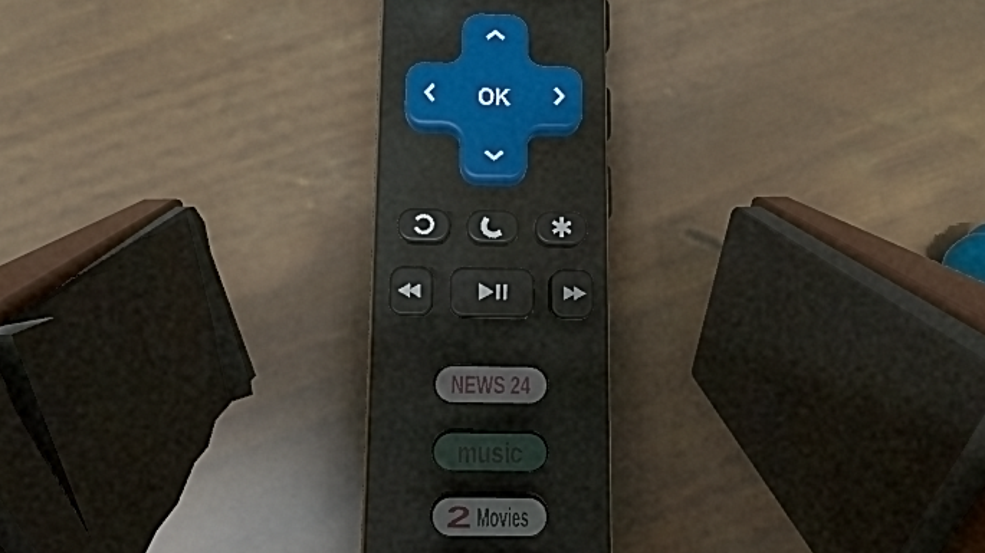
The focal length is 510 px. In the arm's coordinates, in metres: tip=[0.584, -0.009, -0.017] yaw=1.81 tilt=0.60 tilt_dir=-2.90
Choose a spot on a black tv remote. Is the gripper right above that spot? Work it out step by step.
Black tv remote: pixel (483, 355)
Where the gripper would land: (471, 308)
Offset right in the image ~ 0.001 m
Offset up in the image ~ -0.008 m
Image right, in the arm's axes = (cos(yaw), sin(yaw)) = (cos(1.81), sin(1.81)) = (-0.237, 0.972)
Image up, in the arm's axes = (-sin(yaw), cos(yaw)) = (-0.972, -0.237)
Move = offset right * image right + offset up * image up = 0.001 * (-0.237, 0.972) + (-0.008) * (-0.972, -0.237) = (0.008, 0.003) m
New position = tip + move = (0.584, -0.009) + (0.008, 0.003) = (0.592, -0.006) m
Distance to move = sqrt(0.008**2 + 0.003**2) = 0.009 m
Lined up (within 0.02 m)? 0.009 < 0.02, so yes
